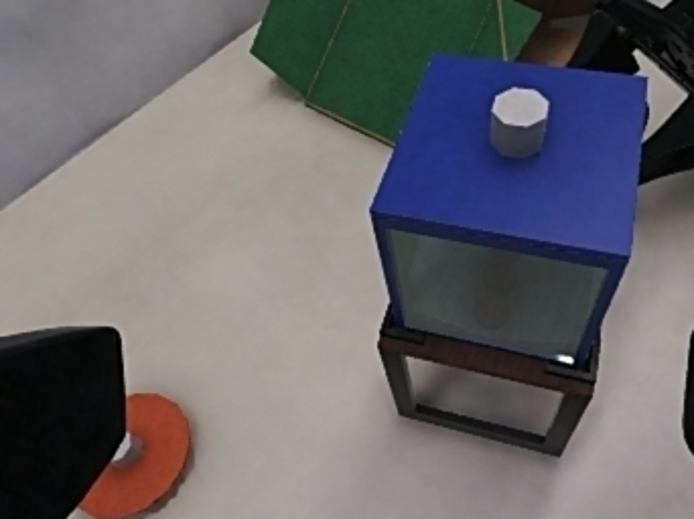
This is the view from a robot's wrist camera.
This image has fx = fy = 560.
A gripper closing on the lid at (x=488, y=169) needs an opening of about 8.3 cm.
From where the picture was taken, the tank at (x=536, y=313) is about 21.3 cm away.
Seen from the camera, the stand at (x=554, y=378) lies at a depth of 24.0 cm.
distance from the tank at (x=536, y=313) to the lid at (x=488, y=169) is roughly 5.9 cm
